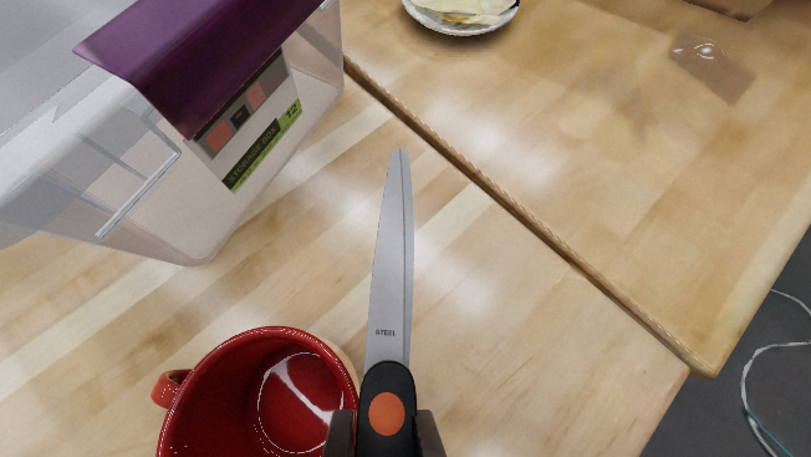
<question>How far do I need to slide sideways to line up with the potato chip at pixel (494, 1)? (in m)</question>
<answer>The lateral offset of the potato chip at pixel (494, 1) from the gripper fingertips is 0.138 m right.</answer>
<question>fingers to the plastic storage box at pixel (278, 67) how far
(in m)</question>
<answer>Straight-line range from the fingertips to the plastic storage box at pixel (278, 67): 0.209 m.</answer>
<question>how much do i slide the jaws over and up or down so they're lined up on pixel (389, 142)
(in m)</question>
<answer>The planar move that aligns the end effector with pixel (389, 142) is 0.013 m right and 0.158 m up.</answer>
<question>What's the planar correction from the current tool axis to pixel (159, 270)? (in m)</question>
<answer>Depth aside, aligning with pixel (159, 270) needs a move of 0.177 m left and 0.038 m up.</answer>
<question>Could you tell me the side and height adjustment to line the gripper up with pixel (626, 95)? (in m)</question>
<answer>Getting the TCP in line with pixel (626, 95) takes 0.265 m right and 0.216 m up.</answer>
